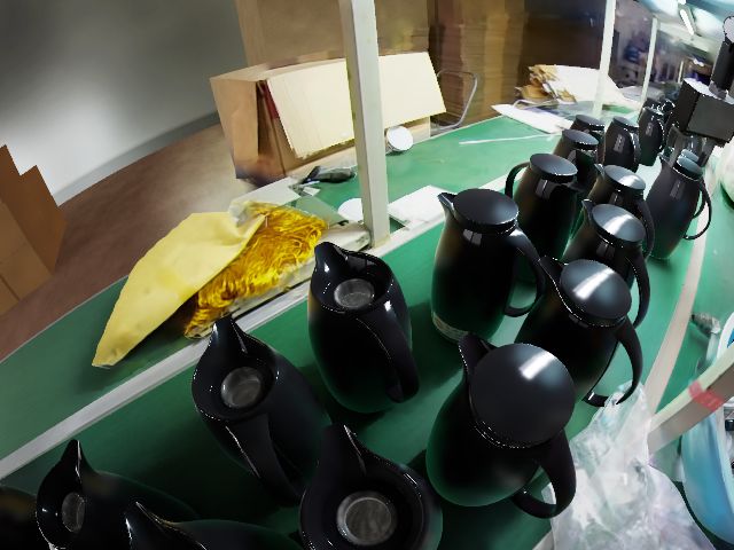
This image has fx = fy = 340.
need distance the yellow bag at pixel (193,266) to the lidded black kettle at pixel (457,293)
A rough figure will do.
42cm
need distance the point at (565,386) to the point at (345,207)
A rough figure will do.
58cm
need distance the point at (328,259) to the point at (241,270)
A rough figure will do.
24cm
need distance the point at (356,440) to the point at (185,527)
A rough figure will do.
14cm
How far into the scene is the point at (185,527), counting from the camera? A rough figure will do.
16cm
